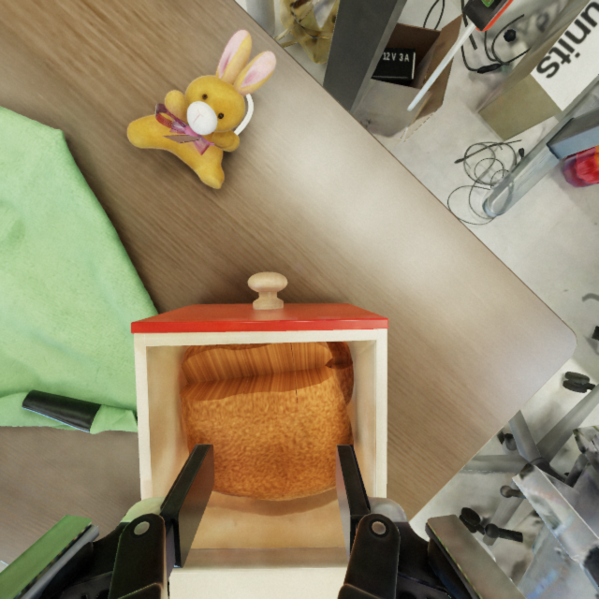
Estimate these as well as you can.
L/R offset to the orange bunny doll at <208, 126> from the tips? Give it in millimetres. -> Left: 38mm
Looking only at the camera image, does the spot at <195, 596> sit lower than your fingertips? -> Yes
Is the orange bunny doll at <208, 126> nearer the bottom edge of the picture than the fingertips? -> No
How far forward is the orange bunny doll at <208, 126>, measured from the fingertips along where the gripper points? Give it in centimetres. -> 4.4cm
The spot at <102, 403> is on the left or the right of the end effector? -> Left
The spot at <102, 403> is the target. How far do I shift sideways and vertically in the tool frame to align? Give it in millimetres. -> Left: 139mm, then down: 17mm
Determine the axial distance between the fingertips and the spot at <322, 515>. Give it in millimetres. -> 28mm
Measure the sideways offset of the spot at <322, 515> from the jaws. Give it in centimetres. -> Right: 2.5cm
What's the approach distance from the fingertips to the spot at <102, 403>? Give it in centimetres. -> 8.2cm
